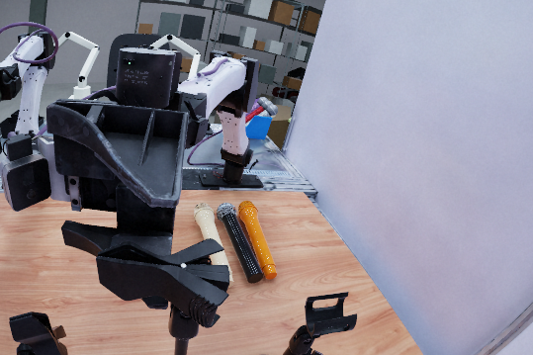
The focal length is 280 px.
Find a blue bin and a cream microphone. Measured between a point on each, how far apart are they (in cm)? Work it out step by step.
Blue bin: at (253, 131), depth ≈ 121.4 cm
Cream microphone: at (209, 225), depth ≈ 62.8 cm
Difference in the image plane ≈ 41.9 cm
Depth difference = 121.4 − 62.8 = 58.6 cm
Total distance = √(difference in the image plane² + depth difference²) = √(41.9² + 58.6²) = 72.0 cm
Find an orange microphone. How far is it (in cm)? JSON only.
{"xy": [247, 207], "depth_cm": 70.8}
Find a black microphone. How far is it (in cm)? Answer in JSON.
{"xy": [228, 213], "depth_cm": 67.8}
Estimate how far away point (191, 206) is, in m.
0.74
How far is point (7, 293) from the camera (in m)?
0.40
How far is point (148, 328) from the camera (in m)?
0.44
